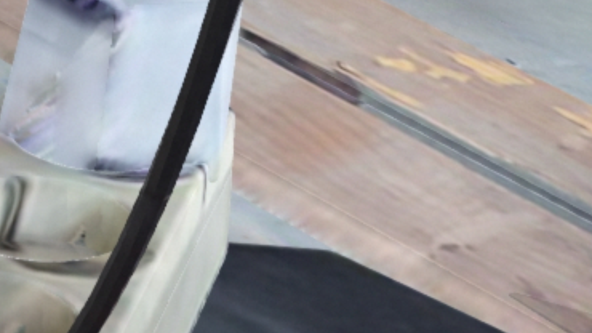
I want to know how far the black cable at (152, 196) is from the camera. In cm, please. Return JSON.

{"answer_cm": 16.2}

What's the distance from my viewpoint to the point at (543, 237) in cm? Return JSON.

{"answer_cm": 105.3}

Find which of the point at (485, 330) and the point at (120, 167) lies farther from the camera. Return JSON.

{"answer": "point at (485, 330)"}

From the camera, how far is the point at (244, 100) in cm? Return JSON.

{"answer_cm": 111.2}

